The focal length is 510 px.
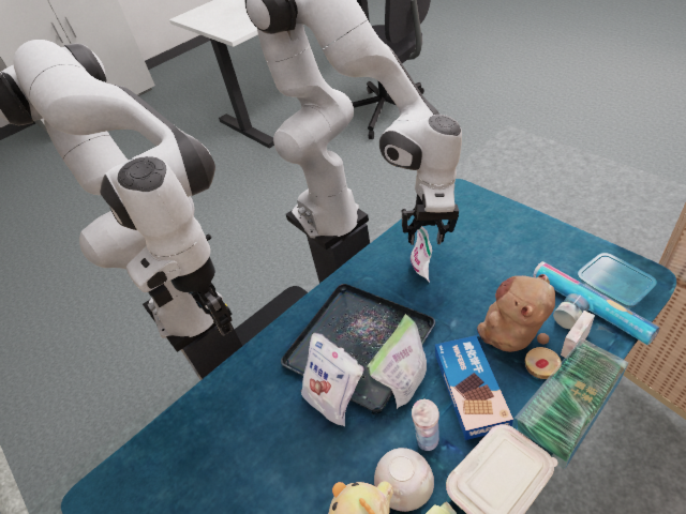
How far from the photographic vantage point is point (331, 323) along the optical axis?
1297 mm

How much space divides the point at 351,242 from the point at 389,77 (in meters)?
0.55

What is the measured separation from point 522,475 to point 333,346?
1.411ft

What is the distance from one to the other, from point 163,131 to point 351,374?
583mm

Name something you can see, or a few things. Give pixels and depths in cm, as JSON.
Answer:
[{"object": "brown capybara figurine", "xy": [511, 304], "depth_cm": 106.6}, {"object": "white bag", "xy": [400, 352], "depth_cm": 107.9}, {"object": "green striped box", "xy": [577, 412], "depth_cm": 97.1}]

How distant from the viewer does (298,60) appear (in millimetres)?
1168

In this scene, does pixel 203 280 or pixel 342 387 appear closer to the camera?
pixel 203 280

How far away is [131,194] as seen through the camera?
70.5cm

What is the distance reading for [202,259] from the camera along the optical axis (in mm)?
815

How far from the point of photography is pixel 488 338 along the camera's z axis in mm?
1156

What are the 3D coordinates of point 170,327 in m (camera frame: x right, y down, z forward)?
(-0.441, 0.180, 1.300)

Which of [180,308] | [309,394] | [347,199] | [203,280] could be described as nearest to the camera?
[203,280]

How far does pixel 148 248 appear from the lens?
78.9cm

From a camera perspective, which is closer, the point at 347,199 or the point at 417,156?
the point at 417,156

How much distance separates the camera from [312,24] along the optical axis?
1023 millimetres

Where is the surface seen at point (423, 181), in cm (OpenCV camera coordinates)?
(18.0, -16.8, 112.8)

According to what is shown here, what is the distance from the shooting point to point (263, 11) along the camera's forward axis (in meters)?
1.01

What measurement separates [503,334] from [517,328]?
0.04 meters
